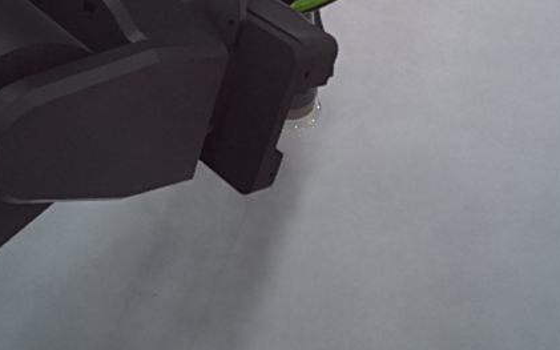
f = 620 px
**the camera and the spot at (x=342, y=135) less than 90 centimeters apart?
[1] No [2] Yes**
[2]

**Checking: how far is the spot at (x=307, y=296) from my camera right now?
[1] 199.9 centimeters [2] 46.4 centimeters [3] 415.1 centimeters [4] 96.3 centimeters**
[2]

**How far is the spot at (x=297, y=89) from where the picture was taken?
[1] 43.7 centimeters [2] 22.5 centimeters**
[2]

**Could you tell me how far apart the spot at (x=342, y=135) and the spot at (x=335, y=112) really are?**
2.9 centimeters

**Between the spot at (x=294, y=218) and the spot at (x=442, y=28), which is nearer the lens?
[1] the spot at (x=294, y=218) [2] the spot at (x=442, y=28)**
[1]

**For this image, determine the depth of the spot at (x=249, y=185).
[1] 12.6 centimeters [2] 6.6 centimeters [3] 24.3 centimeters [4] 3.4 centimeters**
[3]

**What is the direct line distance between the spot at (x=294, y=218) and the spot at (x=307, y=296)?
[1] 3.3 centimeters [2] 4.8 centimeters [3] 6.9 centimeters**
[3]

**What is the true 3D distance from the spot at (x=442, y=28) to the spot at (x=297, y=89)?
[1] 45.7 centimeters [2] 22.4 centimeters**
[1]

